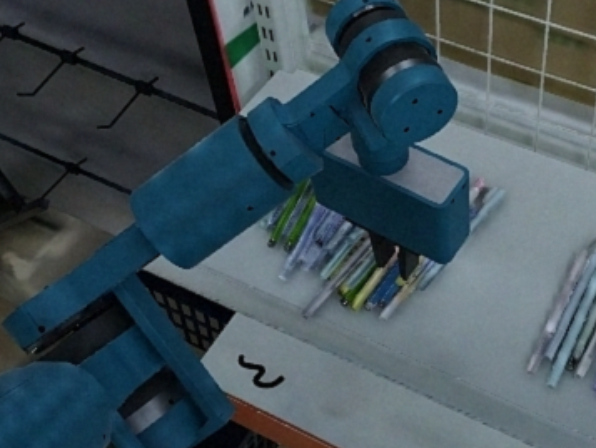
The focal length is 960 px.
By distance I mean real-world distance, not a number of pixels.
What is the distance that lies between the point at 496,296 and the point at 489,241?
0.07m

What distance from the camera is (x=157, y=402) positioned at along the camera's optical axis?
2.262 ft

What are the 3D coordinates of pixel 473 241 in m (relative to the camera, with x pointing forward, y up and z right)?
(0.965, -0.018, 0.178)

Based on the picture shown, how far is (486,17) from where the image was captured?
96.7 cm

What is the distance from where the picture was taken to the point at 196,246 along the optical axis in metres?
0.67

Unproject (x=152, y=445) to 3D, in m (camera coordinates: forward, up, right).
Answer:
(0.685, -0.153, -0.099)

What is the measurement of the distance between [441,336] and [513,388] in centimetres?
8.5

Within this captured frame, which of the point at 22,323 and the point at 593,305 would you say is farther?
the point at 593,305

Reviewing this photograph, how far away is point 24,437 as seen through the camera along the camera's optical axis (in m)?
0.50

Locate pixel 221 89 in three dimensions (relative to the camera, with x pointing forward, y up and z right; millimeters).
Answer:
(1159, 159, -89)

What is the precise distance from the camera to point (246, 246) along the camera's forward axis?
997 millimetres

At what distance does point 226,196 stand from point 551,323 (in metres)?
0.38

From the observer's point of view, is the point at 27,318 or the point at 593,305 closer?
the point at 27,318

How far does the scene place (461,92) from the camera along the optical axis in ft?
3.46

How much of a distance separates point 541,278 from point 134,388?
43.5 cm

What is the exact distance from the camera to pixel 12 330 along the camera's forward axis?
2.286 feet

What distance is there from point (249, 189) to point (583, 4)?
429 mm

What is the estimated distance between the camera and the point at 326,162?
80.4 centimetres

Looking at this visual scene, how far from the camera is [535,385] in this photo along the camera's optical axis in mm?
856

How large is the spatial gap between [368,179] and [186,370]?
0.695ft
